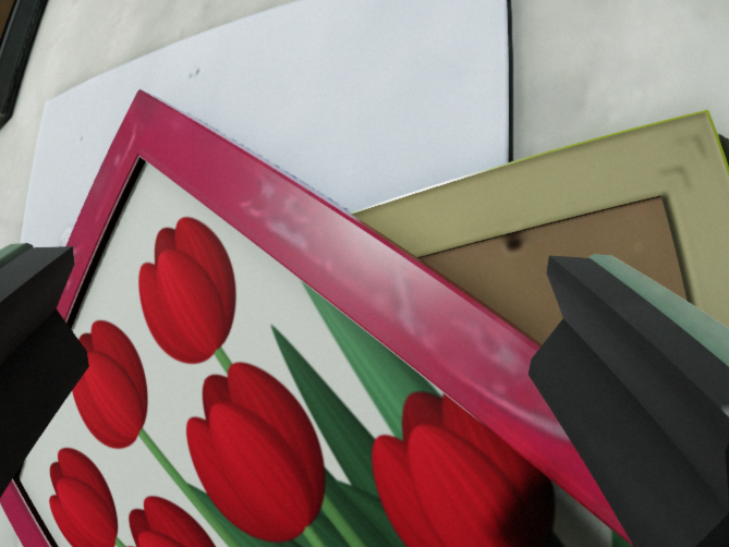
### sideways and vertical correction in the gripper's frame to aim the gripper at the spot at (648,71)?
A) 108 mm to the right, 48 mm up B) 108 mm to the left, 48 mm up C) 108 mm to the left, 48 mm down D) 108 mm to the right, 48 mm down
A)

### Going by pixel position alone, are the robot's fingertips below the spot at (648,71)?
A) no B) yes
B)

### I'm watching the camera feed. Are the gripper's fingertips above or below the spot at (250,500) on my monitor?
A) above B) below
A)

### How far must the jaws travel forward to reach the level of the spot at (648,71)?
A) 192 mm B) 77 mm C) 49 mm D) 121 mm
B)

